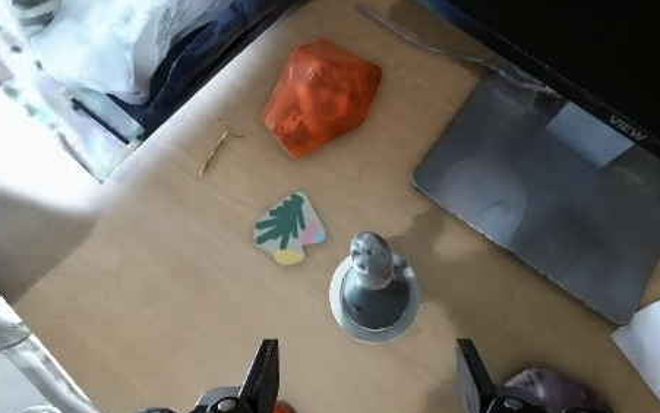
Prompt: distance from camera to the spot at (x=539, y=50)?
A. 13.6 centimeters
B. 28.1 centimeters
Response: B.

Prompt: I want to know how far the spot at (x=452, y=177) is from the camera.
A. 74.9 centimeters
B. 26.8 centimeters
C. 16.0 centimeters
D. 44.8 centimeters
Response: D.

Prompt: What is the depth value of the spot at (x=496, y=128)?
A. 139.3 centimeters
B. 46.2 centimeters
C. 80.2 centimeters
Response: B.

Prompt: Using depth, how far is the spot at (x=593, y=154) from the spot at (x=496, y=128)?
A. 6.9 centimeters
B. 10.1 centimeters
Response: B.

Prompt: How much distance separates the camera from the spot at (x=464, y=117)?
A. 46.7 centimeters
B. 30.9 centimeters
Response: A.

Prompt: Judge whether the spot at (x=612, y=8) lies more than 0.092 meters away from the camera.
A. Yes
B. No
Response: A.

